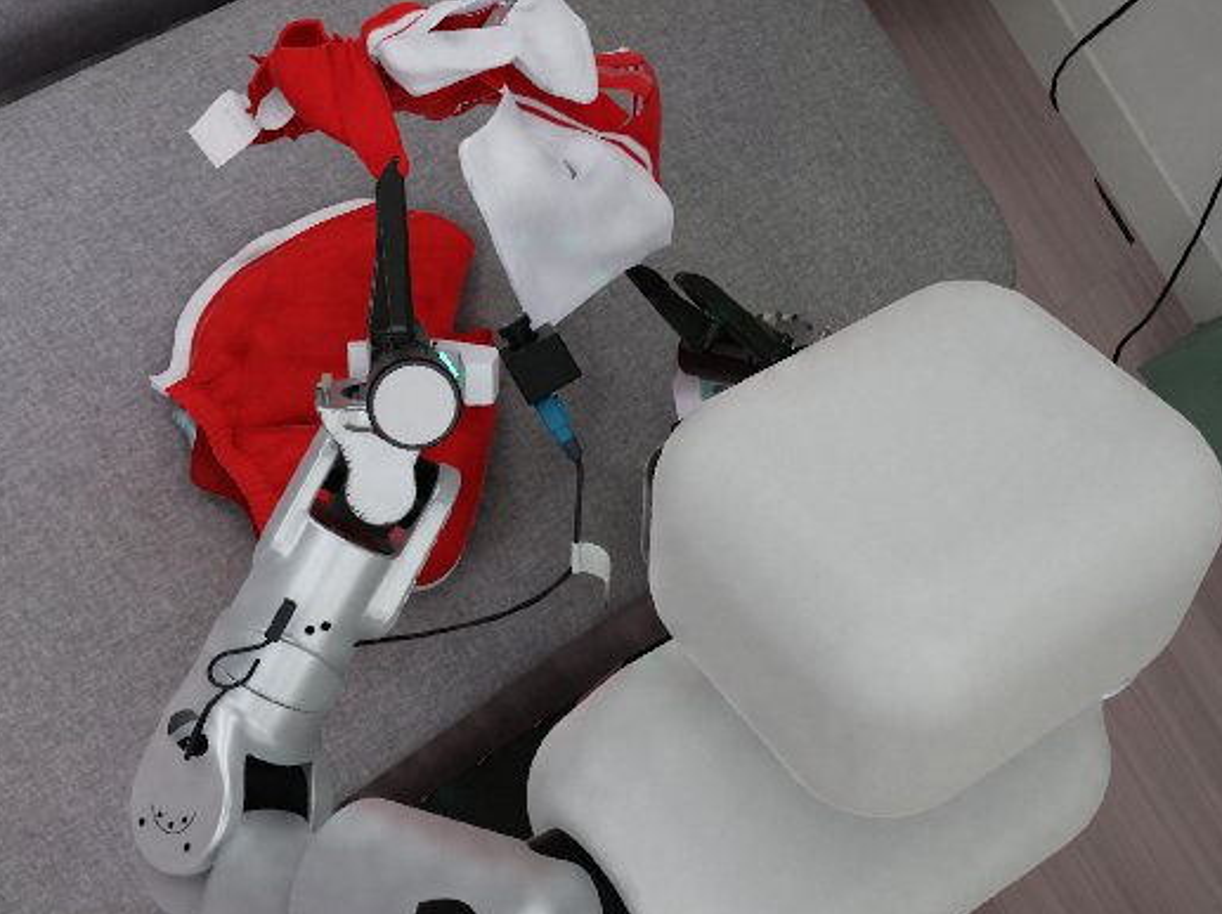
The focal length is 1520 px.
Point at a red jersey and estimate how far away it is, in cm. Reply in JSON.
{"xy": [325, 81], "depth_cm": 72.2}
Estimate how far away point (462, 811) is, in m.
1.26
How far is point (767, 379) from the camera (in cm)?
53.2
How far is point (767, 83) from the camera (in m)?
1.25
